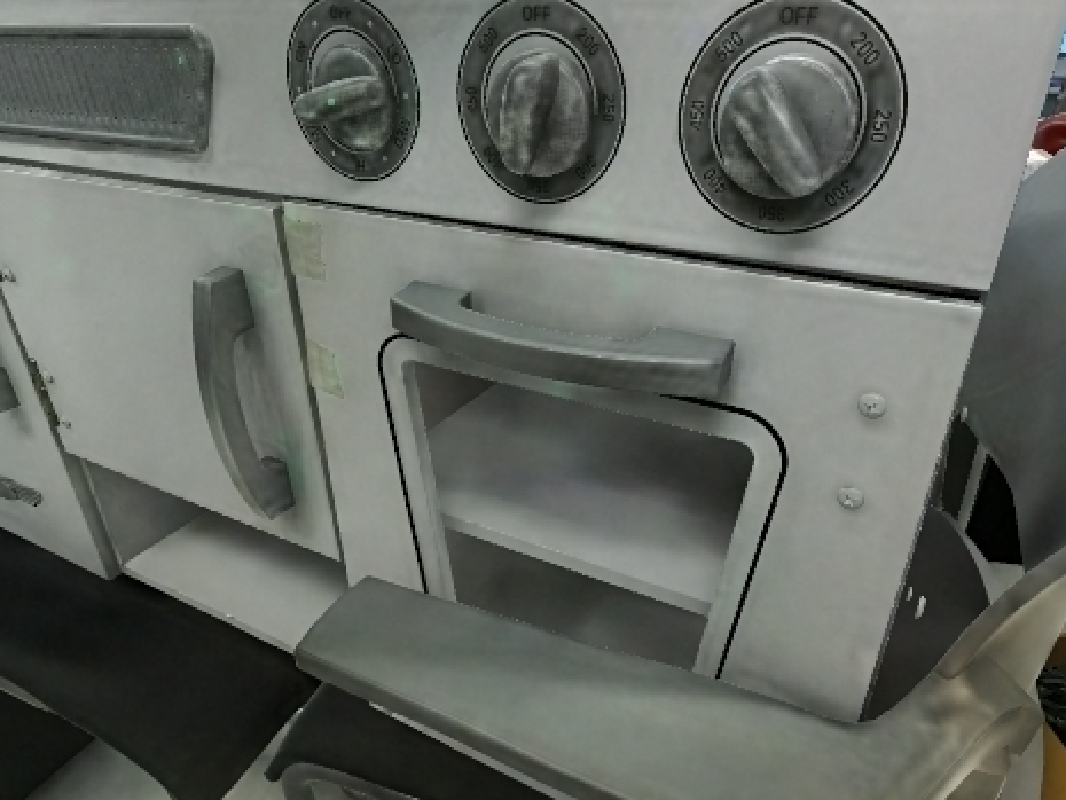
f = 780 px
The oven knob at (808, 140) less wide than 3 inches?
Yes.
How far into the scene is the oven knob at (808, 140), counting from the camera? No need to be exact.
8 inches.
